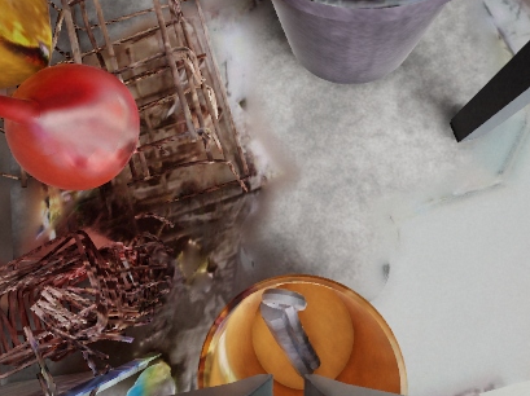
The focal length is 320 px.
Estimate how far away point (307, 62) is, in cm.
56.8
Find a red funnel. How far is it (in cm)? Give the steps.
Position in the image: (60, 102)
Edges: (41, 69), (76, 189)
Apparent size = √((76 - 41)² + (189 - 69)²) = 125 px
Real size ≈ 13.6 cm
Depth = focal length · real size / apparent size = 320 · 13.6 / 125 = 34.8 cm
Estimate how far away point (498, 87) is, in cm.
41.4
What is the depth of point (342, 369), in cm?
48.8
